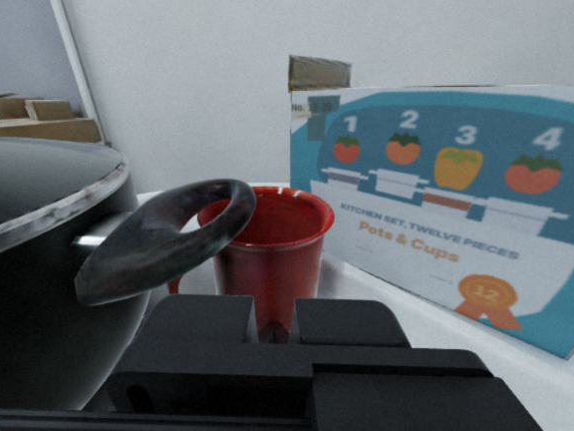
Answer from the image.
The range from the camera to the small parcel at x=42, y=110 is 0.69 metres.
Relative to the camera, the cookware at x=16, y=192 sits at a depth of 0.08 metres.
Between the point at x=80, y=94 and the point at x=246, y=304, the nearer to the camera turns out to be the point at x=246, y=304.
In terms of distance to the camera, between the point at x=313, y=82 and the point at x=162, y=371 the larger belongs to the point at x=313, y=82.
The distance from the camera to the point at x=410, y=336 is 0.16 metres.
